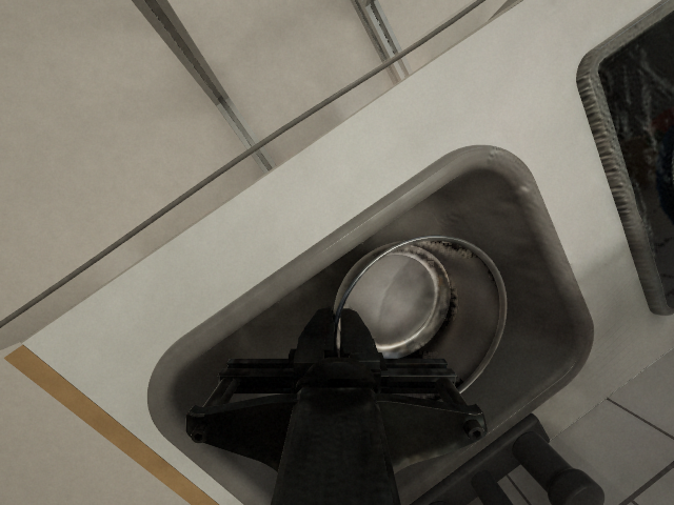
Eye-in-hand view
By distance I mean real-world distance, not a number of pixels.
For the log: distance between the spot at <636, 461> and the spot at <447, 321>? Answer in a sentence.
The spot at <636, 461> and the spot at <447, 321> are 0.131 m apart.

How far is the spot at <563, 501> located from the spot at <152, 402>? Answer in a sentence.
The spot at <563, 501> and the spot at <152, 402> sit about 0.226 m from each other.

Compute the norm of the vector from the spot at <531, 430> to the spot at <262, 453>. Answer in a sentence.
The distance of the spot at <531, 430> from the spot at <262, 453> is about 0.186 m.

